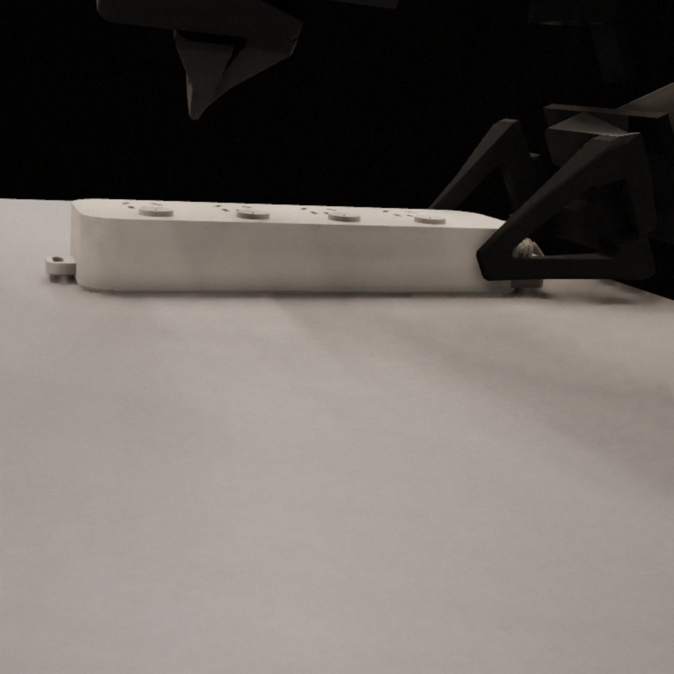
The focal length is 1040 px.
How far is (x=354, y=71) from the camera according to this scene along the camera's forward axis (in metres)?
1.787

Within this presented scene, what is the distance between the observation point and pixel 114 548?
19.7cm

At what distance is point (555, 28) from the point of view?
6.081ft

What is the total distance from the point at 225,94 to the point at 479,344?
1.447 m

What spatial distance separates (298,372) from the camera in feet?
1.075

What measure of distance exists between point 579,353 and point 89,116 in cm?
147.3

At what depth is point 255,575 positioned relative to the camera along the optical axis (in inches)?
7.48

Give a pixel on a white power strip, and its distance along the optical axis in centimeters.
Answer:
(102,235), 41.9 centimeters

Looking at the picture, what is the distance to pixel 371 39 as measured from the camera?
5.873 ft

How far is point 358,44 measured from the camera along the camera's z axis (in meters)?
1.779

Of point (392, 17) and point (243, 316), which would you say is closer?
point (243, 316)

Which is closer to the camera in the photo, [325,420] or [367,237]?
[325,420]

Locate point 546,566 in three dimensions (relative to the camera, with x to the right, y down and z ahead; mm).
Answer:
(41, 45, 202)

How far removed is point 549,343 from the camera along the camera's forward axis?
39.3 cm

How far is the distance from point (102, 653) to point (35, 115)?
1665 mm

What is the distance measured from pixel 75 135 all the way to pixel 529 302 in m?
1.390

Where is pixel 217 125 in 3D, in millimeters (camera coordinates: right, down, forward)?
(-203, -357, 1762)

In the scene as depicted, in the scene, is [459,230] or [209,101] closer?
[209,101]
